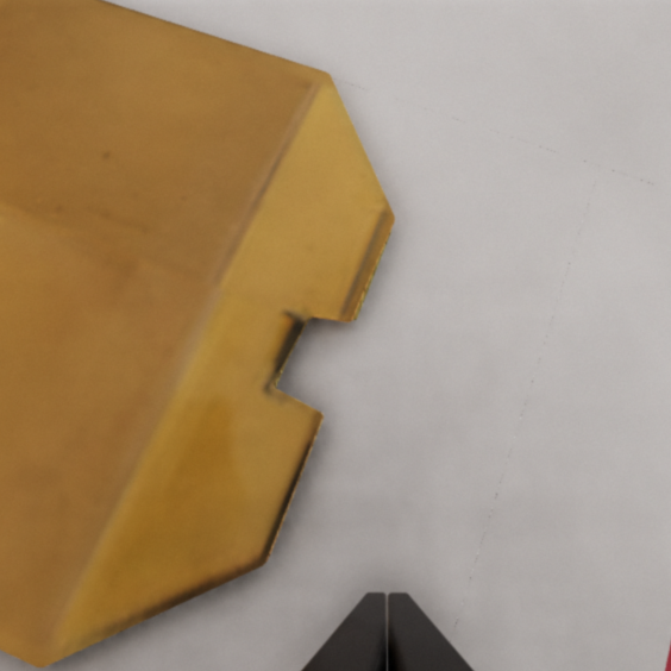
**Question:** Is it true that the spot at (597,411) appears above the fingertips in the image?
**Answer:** Yes

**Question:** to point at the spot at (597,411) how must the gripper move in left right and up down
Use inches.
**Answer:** Right: 2 inches, then up: 1 inch

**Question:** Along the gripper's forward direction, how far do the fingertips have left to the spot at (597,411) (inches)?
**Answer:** Roughly 1 inch

